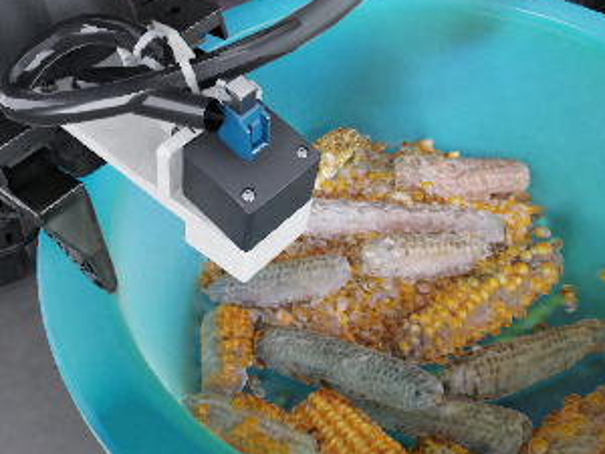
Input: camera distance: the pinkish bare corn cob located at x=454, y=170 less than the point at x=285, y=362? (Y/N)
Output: N
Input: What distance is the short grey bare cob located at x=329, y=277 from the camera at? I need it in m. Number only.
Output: 0.567
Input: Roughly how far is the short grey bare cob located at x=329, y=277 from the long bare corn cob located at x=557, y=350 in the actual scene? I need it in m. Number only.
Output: 0.145
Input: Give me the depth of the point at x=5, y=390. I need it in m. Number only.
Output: 0.573
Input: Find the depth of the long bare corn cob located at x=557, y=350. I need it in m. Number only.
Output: 0.546
